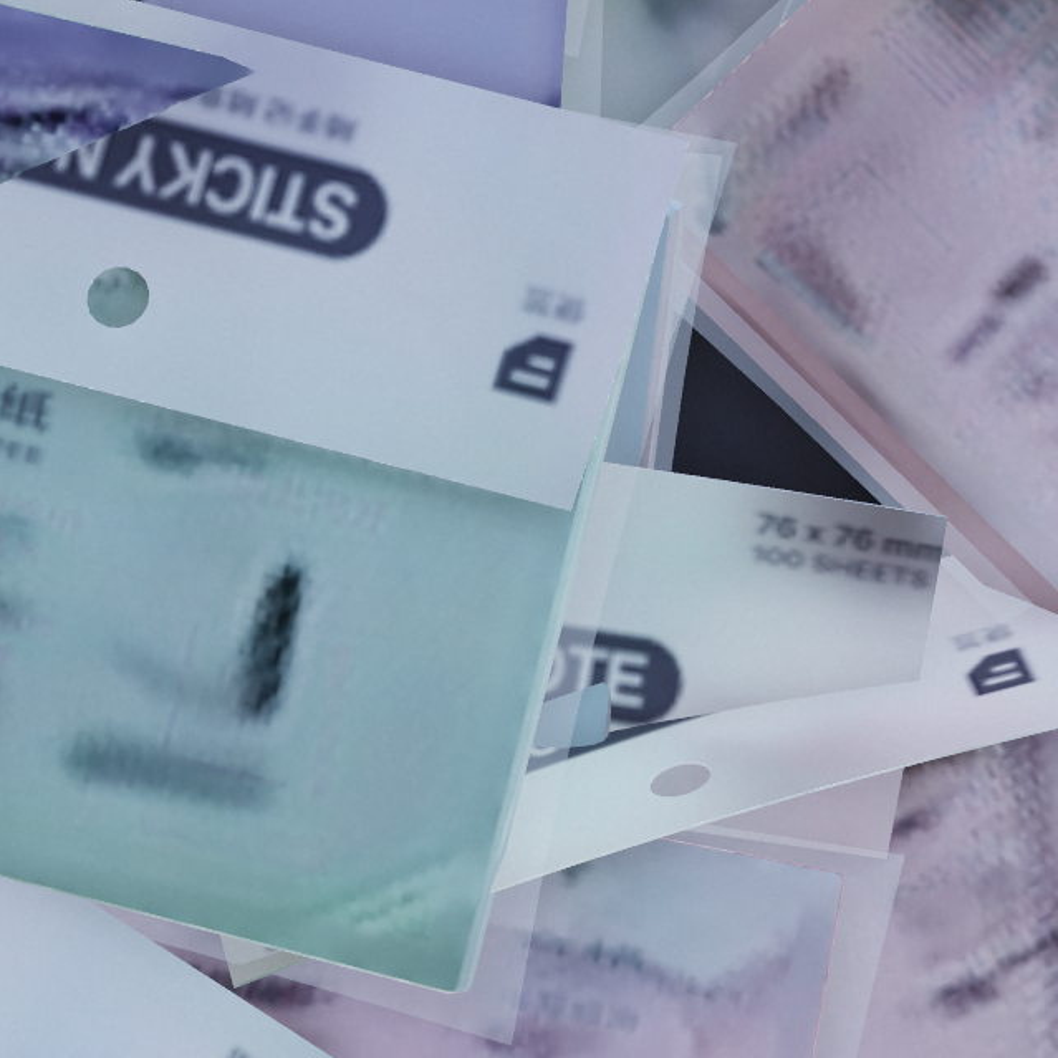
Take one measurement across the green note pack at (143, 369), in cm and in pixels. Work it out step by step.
Actual size ~ 7.9 cm
Edge pixels: (16, 880), (230, 24)
Size in pixels = sqrt((230 - 16)**2 + (880 - 24)**2) = 882 px
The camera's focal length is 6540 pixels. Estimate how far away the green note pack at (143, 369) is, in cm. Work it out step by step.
Distance from the camera = focal length * actual size / size in pixels = 6540 * 7.9 / 882 = 58.6 cm
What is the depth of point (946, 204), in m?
0.604
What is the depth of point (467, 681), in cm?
57.7
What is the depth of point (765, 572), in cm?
58.9
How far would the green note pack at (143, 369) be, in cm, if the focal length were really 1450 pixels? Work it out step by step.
Distance from the camera = focal length * actual size / size in pixels = 1450 * 7.9 / 882 = 13.0 cm
